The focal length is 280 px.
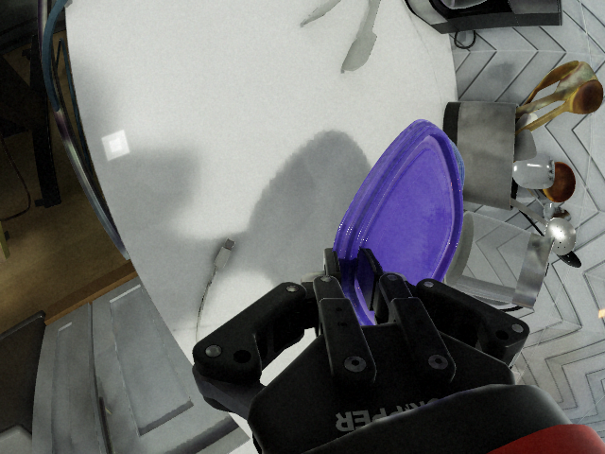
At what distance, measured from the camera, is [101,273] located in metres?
0.90

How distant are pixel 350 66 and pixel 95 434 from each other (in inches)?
28.69

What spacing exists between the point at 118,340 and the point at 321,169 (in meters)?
0.69

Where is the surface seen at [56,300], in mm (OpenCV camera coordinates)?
(-981, 292, 775)

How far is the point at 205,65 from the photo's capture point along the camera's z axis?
0.622ft

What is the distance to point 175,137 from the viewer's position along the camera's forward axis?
7.52 inches

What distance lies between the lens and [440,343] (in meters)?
0.07

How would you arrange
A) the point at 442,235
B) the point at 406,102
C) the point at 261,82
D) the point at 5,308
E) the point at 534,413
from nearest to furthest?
the point at 534,413
the point at 261,82
the point at 442,235
the point at 406,102
the point at 5,308

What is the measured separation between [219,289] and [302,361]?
18.6 cm

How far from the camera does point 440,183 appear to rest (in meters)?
0.22

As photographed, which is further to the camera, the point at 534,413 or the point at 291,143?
the point at 291,143

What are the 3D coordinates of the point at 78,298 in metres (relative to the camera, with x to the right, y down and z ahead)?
(-0.827, 0.264, 0.774)

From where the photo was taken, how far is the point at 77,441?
296mm

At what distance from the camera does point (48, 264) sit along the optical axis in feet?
2.44

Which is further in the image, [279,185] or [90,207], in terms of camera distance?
[90,207]

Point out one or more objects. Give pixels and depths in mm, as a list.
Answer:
- narrow cabinet door (72, 370): 472 mm
- brown wooden spoon (564, 68): 246 mm

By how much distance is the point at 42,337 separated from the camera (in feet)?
2.08

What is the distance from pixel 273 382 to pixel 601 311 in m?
0.77
